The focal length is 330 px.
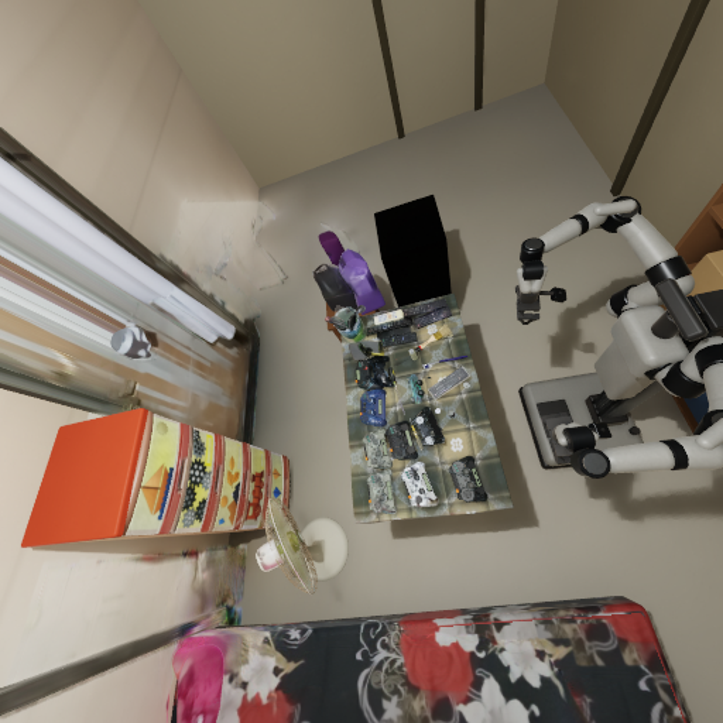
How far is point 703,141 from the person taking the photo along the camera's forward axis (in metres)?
1.730

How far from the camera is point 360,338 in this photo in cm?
154.6

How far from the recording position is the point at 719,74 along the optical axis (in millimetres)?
1577

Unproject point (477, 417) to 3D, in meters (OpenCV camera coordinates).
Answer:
(0.451, 0.216, 1.272)

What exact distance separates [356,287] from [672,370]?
142.2cm

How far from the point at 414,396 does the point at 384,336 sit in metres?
0.323

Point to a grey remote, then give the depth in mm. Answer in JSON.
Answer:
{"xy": [456, 374], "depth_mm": 1346}

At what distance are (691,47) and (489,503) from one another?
2505mm

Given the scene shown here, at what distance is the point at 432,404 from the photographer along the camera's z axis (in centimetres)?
134.4

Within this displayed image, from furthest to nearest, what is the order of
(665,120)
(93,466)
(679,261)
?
(665,120) → (93,466) → (679,261)

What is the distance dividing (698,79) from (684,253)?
3.140 ft

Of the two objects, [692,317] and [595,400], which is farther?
[595,400]

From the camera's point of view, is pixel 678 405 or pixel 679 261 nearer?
pixel 679 261

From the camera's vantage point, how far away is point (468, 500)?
44.47 inches

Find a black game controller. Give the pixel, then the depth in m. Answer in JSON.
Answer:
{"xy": [400, 441], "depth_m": 1.280}

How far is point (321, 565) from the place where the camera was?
1991 mm

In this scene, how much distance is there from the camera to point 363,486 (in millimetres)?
1290

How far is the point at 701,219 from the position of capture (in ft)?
4.536

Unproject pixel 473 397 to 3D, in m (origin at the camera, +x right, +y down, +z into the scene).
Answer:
(0.447, 0.143, 1.308)

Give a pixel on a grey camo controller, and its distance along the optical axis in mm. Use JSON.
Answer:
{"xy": [384, 503], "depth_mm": 1205}
